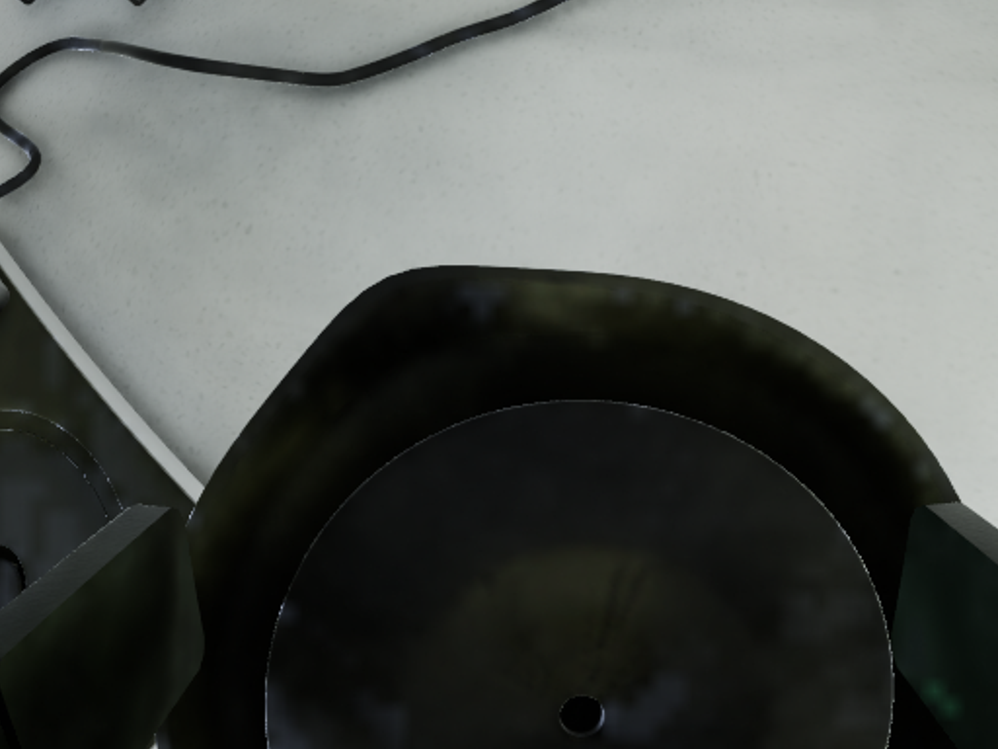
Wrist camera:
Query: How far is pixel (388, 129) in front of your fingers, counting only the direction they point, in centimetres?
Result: 24.7
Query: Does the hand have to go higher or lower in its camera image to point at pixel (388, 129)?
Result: up
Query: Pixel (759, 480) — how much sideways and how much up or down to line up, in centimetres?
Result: 3.0 to the right / 0.5 up
